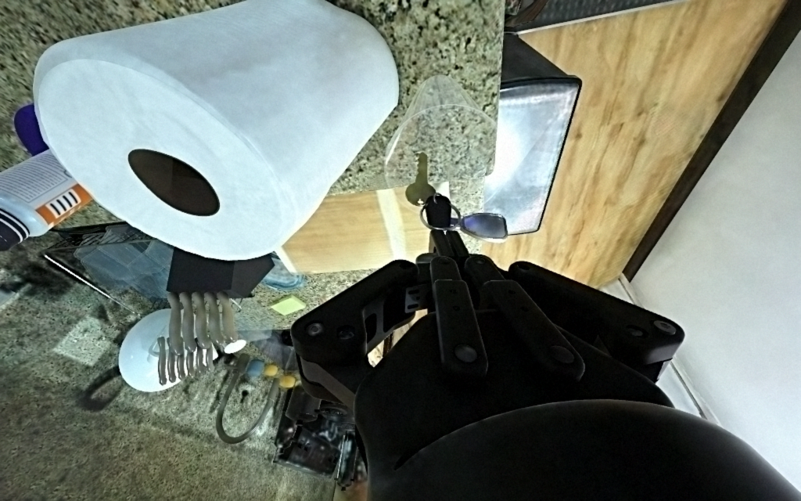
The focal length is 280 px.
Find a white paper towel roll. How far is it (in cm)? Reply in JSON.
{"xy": [260, 156], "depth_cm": 15.2}
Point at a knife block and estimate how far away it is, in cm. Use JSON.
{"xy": [226, 274], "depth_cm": 63.5}
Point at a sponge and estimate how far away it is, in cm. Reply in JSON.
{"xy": [292, 304], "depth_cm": 96.9}
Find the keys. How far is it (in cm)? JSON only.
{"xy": [438, 218], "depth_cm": 18.5}
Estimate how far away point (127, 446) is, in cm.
90.8
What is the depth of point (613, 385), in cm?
7.3
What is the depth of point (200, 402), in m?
1.172
